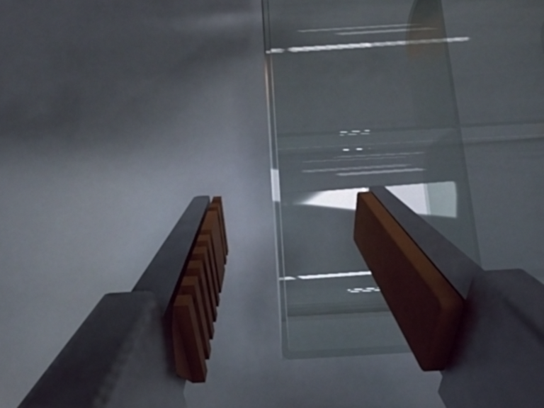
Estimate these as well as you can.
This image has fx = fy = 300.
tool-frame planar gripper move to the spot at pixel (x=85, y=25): 3.3 inches to the left and 2.0 inches up.
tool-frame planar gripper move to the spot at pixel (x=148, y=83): 2.2 inches to the left and 1.1 inches up.
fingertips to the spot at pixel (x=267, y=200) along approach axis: 1.6 inches.
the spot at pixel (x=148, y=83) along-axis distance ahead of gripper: 2.8 inches.
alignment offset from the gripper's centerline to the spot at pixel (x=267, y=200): 0.2 inches to the left and 0.5 inches down.
